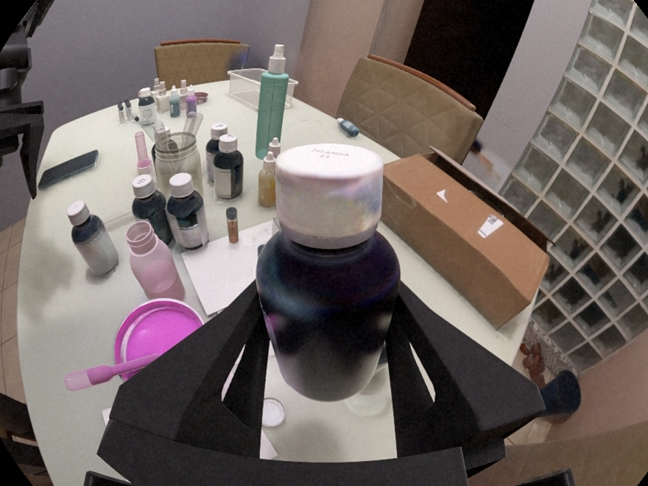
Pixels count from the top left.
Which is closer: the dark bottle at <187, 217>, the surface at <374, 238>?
the surface at <374, 238>

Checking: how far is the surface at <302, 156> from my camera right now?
~0.065 metres

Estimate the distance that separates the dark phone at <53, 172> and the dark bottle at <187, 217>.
~0.478 metres

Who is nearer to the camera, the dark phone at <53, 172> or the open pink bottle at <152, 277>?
the open pink bottle

